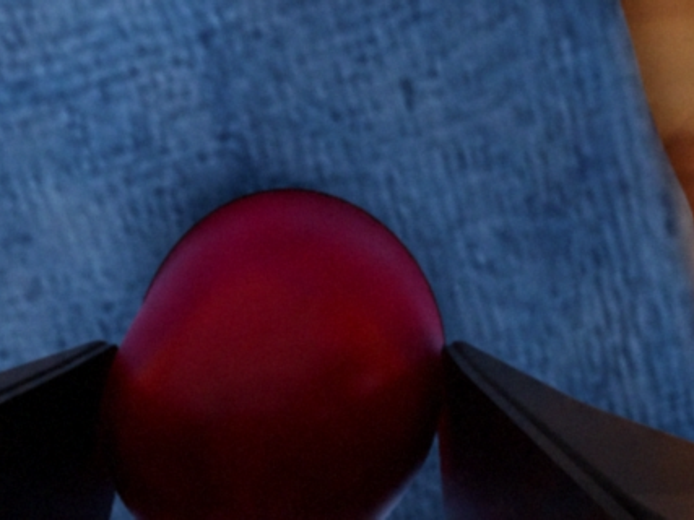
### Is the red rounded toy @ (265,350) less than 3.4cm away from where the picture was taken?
no

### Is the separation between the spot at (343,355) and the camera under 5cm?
no

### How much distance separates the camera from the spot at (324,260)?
approximately 9.5cm

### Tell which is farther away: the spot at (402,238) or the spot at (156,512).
the spot at (402,238)

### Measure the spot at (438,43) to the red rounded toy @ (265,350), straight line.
approximately 5.3cm

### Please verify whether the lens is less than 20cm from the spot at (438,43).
yes

